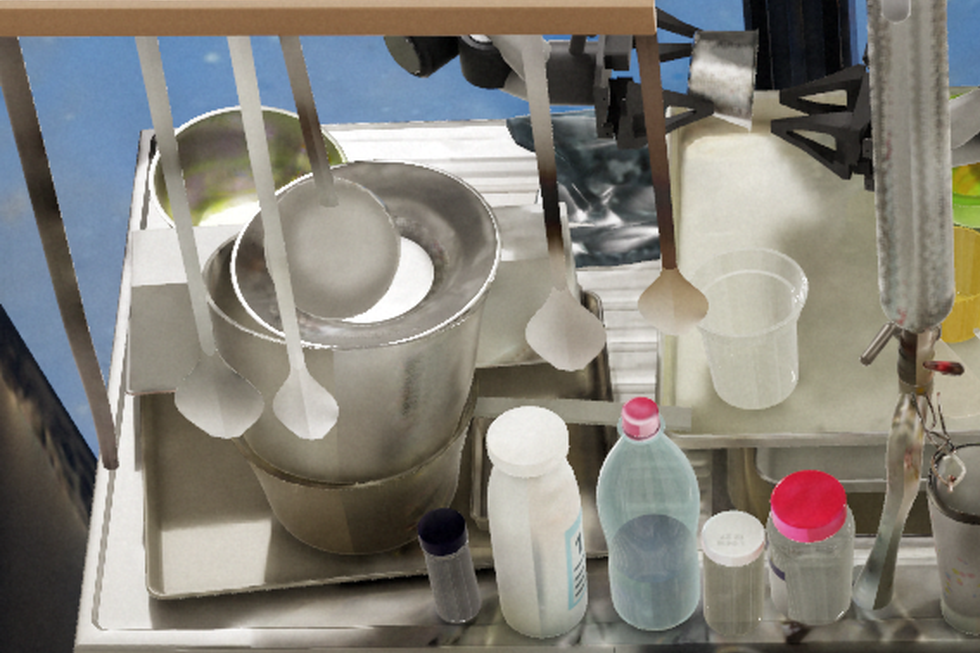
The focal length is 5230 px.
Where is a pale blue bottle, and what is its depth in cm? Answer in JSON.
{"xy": [668, 574], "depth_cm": 435.2}
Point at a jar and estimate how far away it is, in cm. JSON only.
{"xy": [818, 588], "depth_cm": 436.2}
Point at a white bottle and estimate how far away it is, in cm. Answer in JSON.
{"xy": [534, 569], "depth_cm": 434.6}
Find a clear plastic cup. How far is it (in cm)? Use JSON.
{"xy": [768, 296], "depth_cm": 455.3}
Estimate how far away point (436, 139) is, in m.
4.826
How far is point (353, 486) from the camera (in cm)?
437.5
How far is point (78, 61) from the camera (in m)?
6.014
